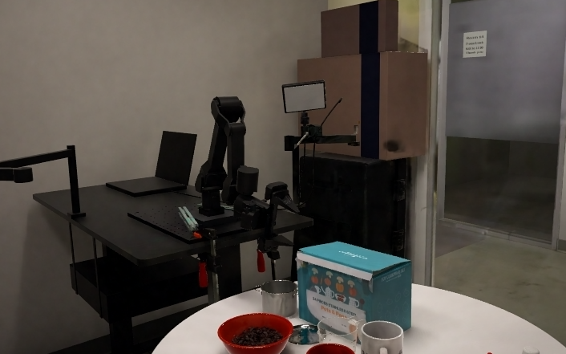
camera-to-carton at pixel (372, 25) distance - 8.3 feet.
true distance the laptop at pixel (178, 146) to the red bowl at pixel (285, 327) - 4.6 feet.
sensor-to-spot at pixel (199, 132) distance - 9.1 feet.
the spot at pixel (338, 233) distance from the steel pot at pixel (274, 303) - 4.9 feet.
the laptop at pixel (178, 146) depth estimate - 7.8 feet.
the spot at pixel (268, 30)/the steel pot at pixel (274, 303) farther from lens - The spot at pixel (268, 30).
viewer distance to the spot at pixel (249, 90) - 9.7 feet.
